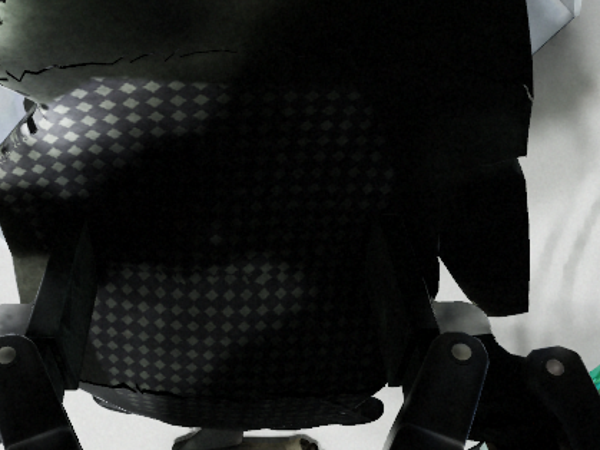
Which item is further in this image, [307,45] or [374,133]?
[374,133]

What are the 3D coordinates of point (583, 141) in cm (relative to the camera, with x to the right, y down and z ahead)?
(15.6, -4.1, 28.0)

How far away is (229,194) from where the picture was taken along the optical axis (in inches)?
4.94

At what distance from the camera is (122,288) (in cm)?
13.6

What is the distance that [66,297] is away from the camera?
107 mm

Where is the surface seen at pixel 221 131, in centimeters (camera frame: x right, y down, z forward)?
(-1.6, -1.9, 11.3)

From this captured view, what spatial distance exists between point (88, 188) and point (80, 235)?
11 millimetres

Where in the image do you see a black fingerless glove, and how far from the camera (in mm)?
(297,69), 102 mm

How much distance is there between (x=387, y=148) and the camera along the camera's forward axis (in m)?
0.12

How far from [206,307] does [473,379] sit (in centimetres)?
7.0

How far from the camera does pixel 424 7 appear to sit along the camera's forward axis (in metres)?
0.08

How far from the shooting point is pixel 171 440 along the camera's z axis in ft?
1.48

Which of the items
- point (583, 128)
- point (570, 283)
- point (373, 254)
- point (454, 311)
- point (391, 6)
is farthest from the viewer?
point (570, 283)

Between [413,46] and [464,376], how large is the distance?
0.195 feet

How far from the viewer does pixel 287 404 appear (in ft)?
0.52

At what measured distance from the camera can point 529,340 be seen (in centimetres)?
40.6

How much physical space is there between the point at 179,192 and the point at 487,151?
0.230ft

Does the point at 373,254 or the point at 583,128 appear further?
the point at 583,128
